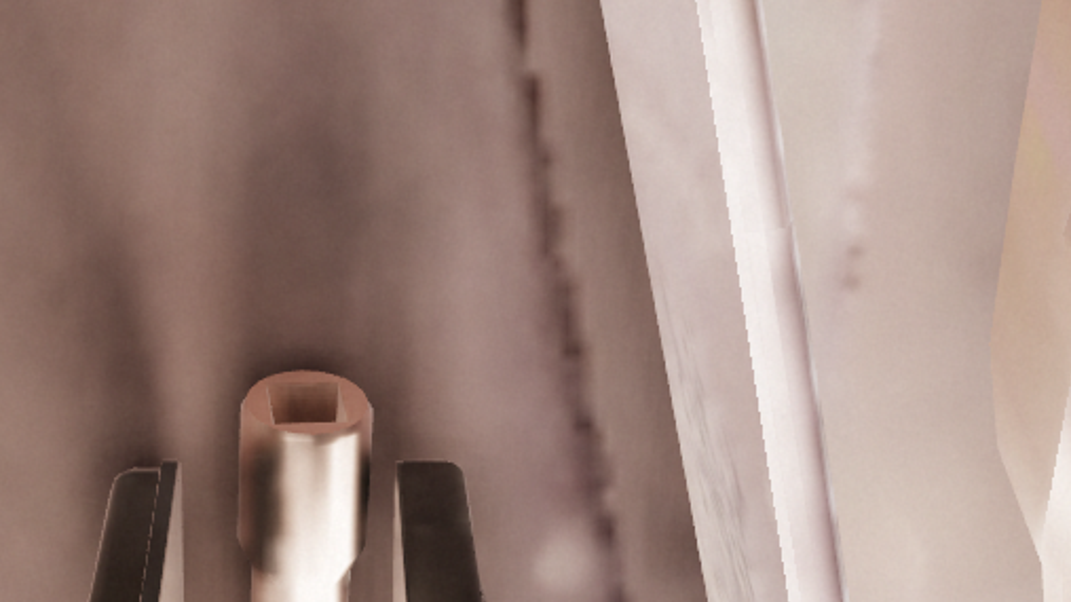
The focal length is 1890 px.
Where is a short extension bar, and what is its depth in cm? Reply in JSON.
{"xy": [313, 533], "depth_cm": 16.8}
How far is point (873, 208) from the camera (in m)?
0.178
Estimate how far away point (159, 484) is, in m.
0.168
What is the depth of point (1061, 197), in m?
0.158
